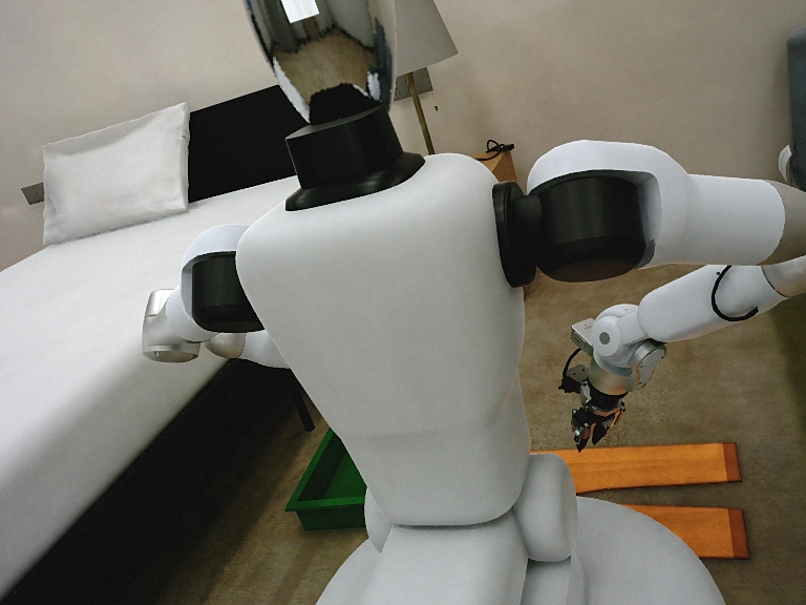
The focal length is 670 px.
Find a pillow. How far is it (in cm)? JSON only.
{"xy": [166, 193], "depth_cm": 259.5}
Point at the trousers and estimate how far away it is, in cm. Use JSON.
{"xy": [674, 471], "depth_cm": 132.1}
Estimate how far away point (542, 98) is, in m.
2.317
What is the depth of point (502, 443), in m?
0.700
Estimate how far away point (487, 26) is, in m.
2.266
